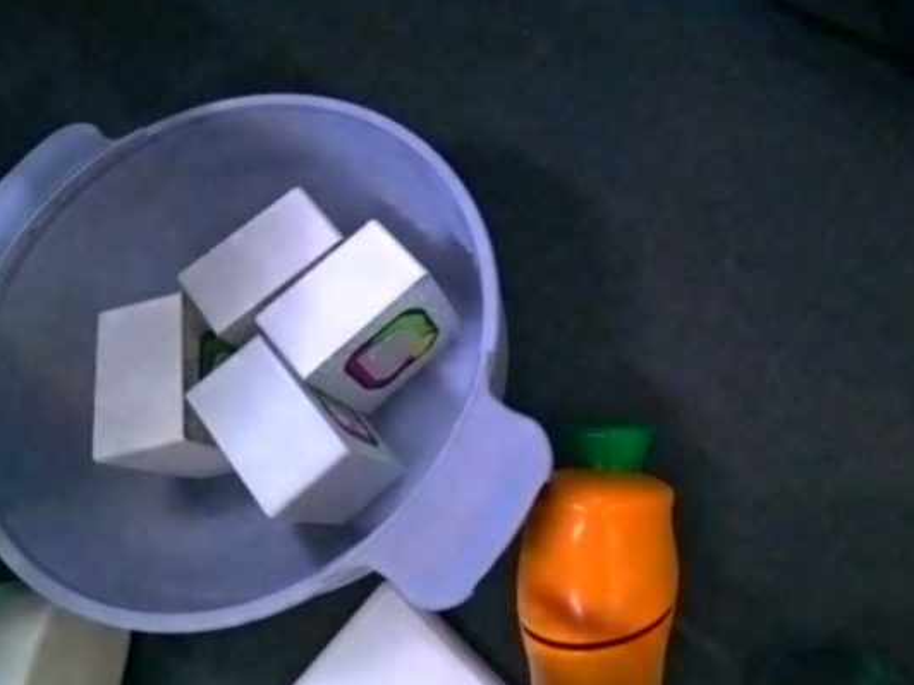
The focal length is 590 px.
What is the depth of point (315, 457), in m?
0.124
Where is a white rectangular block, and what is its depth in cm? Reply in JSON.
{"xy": [339, 452], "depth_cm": 12.4}
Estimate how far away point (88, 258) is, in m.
0.150
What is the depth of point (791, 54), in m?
0.202
